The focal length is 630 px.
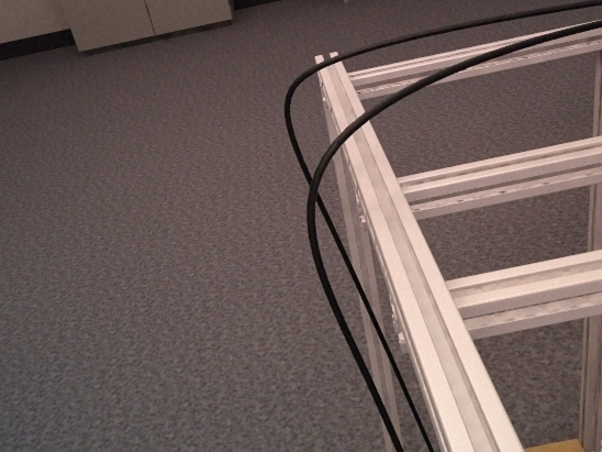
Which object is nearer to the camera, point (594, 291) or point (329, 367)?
point (594, 291)

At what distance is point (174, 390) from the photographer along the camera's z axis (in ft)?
3.817

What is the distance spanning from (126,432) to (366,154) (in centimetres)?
89.4

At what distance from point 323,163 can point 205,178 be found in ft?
5.449

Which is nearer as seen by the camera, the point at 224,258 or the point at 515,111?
the point at 224,258

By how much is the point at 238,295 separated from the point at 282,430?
404 millimetres

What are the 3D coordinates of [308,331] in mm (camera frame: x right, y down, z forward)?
(14, 205, 1233)

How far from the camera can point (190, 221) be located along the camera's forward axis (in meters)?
1.712

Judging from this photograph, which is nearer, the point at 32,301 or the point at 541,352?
the point at 541,352

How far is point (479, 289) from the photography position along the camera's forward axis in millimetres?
278

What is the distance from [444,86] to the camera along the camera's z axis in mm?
2204

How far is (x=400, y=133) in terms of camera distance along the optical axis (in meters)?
1.938

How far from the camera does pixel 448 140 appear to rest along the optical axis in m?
1.834

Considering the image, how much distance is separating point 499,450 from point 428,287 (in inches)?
3.13

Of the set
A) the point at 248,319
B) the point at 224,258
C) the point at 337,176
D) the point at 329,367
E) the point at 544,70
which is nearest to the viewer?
the point at 337,176

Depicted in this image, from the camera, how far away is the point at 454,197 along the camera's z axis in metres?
0.365

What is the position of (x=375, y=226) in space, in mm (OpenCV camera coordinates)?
(34, 0, 293)

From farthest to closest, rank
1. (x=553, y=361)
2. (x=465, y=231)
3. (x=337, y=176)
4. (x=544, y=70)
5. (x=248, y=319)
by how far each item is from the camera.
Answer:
(x=544, y=70)
(x=465, y=231)
(x=248, y=319)
(x=553, y=361)
(x=337, y=176)

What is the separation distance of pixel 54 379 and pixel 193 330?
286 mm

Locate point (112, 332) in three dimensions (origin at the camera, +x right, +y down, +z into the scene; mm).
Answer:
(-401, 227, 1352)

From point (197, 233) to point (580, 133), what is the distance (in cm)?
106.4

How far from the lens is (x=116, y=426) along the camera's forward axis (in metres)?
1.115

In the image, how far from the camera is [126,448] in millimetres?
1068
